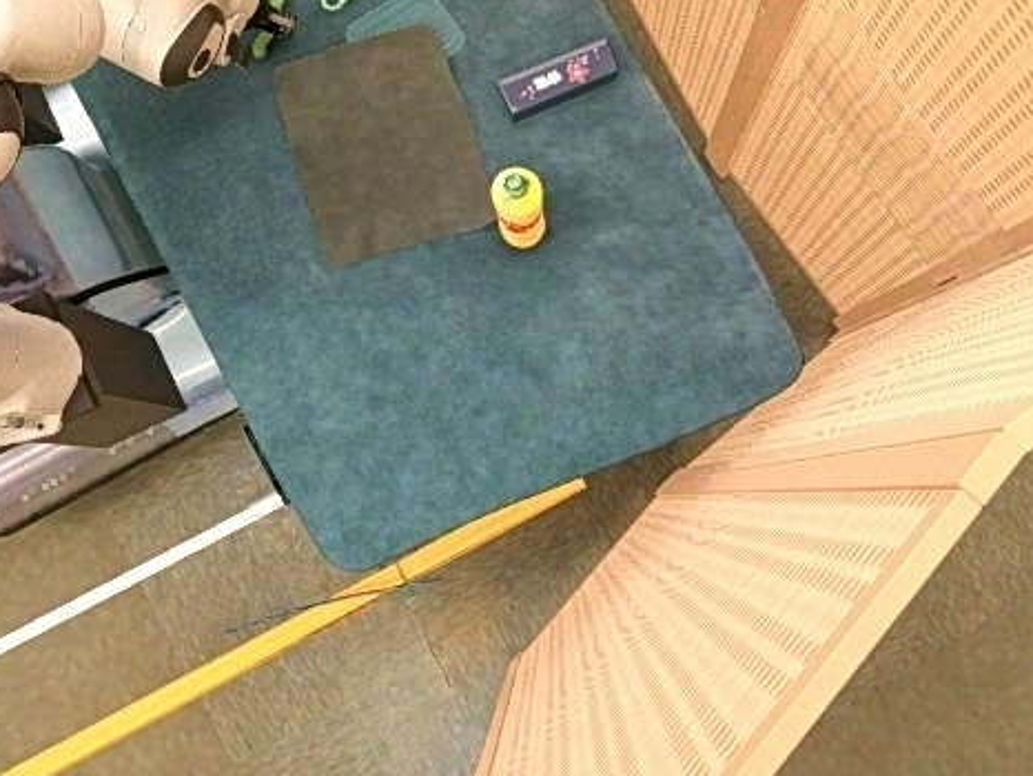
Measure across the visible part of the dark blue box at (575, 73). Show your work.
Actual size ≈ 16.7 cm
Edge pixels: (503, 103), (615, 57)
Size in the image = √((615 - 503)² + (103 - 57)²) = 121 px
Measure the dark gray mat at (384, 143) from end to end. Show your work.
Actual size ≈ 29.5 cm
Edge pixels: (354, 42), (414, 245)
Size in the image = √((414 - 354)² + (245 - 42)²) = 212 px
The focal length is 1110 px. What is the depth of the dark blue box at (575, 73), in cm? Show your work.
Distance from the camera = focal length · actual size / size in the image = 1110 · 16.7 / 121 = 153.2 cm
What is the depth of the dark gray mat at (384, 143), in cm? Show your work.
Distance from the camera = focal length · actual size / size in the image = 1110 · 29.5 / 212 = 154.5 cm
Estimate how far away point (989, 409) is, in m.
0.614
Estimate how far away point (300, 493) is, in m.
1.470
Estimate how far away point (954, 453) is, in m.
0.583
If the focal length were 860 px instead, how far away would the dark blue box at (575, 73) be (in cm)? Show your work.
Distance from the camera = focal length · actual size / size in the image = 860 · 16.7 / 121 = 118.7 cm
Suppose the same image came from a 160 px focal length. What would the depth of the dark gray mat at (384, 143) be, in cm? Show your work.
Distance from the camera = focal length · actual size / size in the image = 160 · 29.5 / 212 = 22.3 cm
